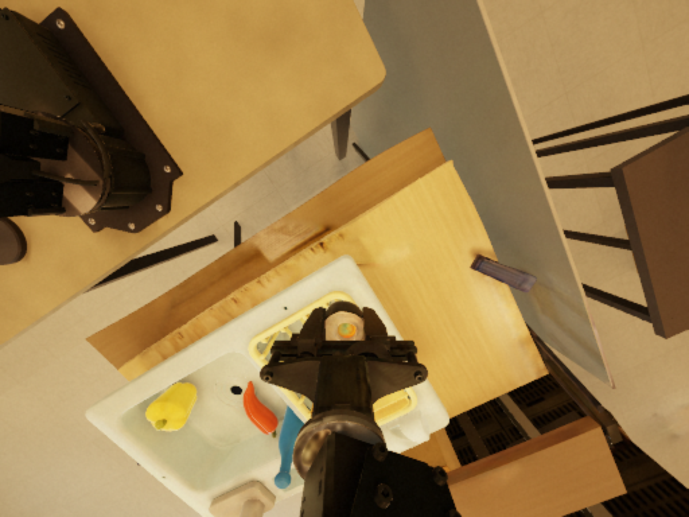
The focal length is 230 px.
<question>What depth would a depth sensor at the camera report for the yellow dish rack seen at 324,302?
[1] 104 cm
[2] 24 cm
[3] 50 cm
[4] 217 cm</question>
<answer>2</answer>
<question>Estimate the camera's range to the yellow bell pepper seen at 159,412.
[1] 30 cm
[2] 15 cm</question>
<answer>1</answer>
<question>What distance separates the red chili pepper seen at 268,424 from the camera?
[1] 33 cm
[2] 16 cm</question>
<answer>1</answer>
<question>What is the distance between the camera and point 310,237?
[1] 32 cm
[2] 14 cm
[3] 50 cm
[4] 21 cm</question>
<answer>1</answer>
